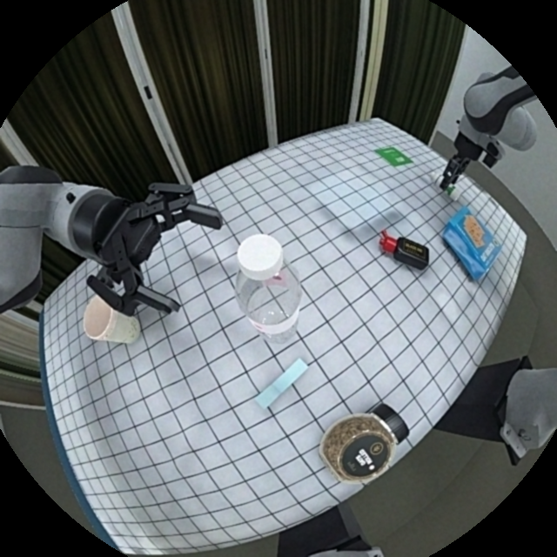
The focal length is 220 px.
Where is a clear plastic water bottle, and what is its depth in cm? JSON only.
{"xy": [264, 310], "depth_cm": 16.8}
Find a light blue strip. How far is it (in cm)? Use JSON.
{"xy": [289, 379], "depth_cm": 28.8}
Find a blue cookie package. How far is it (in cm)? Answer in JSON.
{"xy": [473, 243], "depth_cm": 32.1}
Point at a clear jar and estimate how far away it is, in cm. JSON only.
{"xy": [368, 443], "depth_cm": 18.7}
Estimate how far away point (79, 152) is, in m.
0.443
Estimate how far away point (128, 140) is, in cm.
52.8
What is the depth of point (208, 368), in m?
0.303
